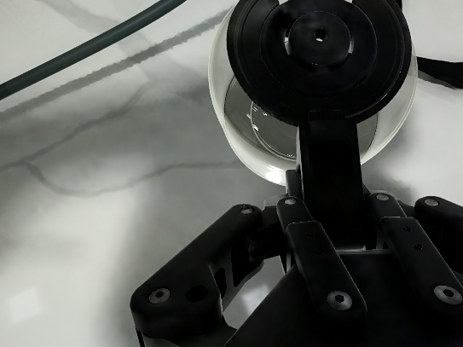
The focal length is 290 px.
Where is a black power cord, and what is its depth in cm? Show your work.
Position in the image: (442, 72)
Opposite edges: (449, 85), (451, 62)
Size in the image = sqrt((451 - 449)**2 + (85 - 62)**2) = 23 px
Actual size ~ 1.8 cm
Depth = focal length * actual size / size in the image = 290 * 1.8 / 23 = 22.7 cm
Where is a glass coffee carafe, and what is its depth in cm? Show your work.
Position in the image: (336, 95)
Opposite edges: (208, 62), (400, 126)
Size in the image = sqrt((400 - 208)**2 + (126 - 62)**2) = 202 px
Actual size ~ 10.9 cm
Depth = focal length * actual size / size in the image = 290 * 10.9 / 202 = 15.6 cm
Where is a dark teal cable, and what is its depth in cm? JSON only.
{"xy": [176, 1], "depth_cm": 18.9}
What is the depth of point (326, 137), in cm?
13.3
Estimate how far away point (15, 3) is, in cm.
26.2
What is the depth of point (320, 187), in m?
0.127
